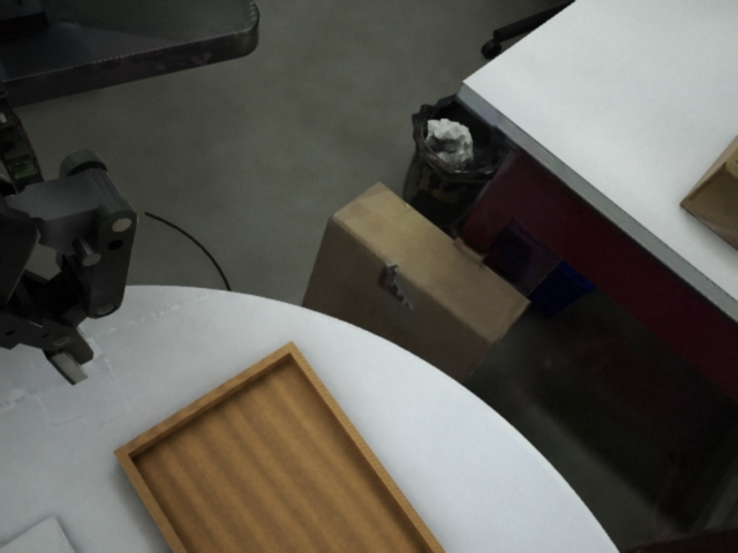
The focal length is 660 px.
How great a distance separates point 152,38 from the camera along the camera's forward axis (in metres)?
0.459

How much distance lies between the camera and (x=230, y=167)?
62.04 inches

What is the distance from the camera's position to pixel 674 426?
1484 millimetres

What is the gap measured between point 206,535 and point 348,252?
0.582m

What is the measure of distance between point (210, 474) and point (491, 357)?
1.024 meters

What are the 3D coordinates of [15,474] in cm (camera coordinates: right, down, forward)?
(-27.9, 15.6, 51.8)

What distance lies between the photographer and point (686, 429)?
148.7 centimetres

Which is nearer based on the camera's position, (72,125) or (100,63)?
(100,63)

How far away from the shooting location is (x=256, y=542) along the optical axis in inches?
20.50

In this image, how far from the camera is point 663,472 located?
1.428 metres

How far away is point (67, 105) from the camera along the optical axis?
1569 mm

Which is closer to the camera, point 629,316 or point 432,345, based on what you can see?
point 432,345

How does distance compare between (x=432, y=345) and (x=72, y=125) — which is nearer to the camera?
(x=432, y=345)

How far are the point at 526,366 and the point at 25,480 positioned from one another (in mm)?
1152

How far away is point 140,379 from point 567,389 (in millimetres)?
1126

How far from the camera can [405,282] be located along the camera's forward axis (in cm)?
99.6

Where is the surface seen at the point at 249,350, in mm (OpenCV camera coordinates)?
(-109, 68, 600)

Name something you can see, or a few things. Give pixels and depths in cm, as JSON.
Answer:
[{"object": "wooden tray", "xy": [383, 475], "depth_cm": 54.6}]
